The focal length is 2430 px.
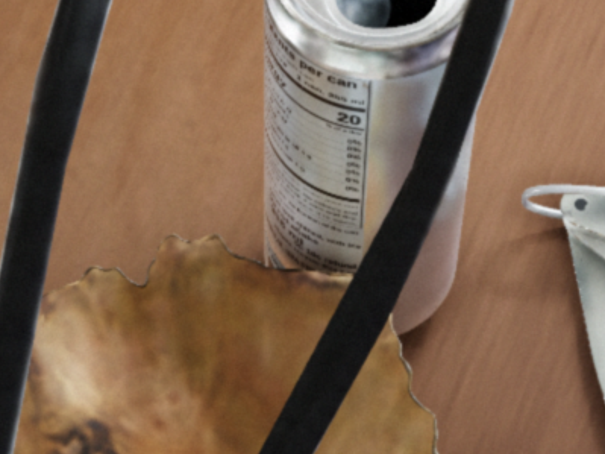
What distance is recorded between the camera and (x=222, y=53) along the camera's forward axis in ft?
2.525

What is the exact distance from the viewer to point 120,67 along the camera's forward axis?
76.7 centimetres

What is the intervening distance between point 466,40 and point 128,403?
402 millimetres

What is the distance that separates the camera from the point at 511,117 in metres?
0.758

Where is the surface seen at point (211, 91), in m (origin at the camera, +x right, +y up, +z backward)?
(-0.028, 0.042, -0.762)

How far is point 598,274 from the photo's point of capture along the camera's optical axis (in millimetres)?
727

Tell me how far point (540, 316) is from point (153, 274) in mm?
122

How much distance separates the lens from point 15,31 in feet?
2.537

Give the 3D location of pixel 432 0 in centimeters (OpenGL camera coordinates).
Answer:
(3.5, 6.0, -64.9)

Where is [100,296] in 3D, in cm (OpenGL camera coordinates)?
(-5.6, -1.9, -67.2)

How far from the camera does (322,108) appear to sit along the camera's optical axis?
2.000ft

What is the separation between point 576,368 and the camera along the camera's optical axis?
71.4 centimetres

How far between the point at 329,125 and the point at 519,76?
165 mm

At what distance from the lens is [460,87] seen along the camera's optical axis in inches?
10.79

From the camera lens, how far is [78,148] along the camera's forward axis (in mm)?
751
